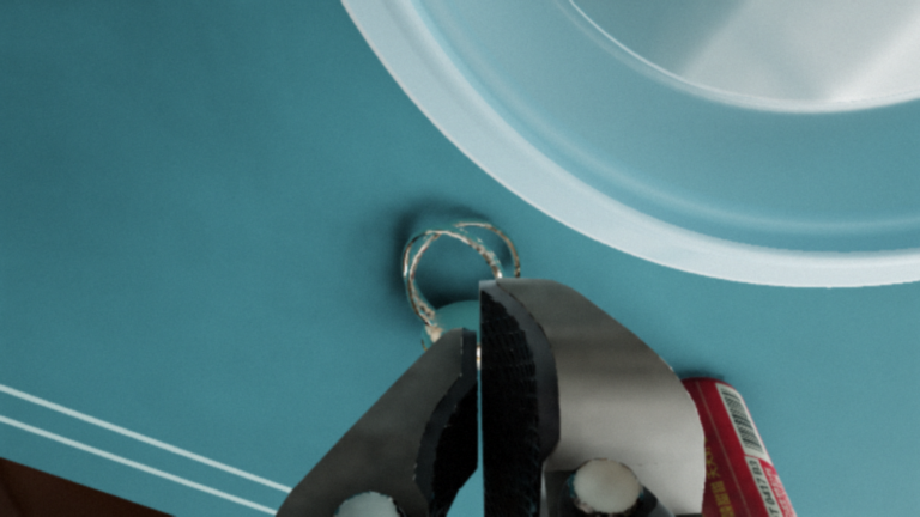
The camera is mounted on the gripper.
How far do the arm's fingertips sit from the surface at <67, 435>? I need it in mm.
182
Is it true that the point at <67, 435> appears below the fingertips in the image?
yes
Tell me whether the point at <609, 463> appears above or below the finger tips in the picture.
below
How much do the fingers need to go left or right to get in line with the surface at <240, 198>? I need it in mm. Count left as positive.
62
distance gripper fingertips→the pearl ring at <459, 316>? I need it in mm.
61
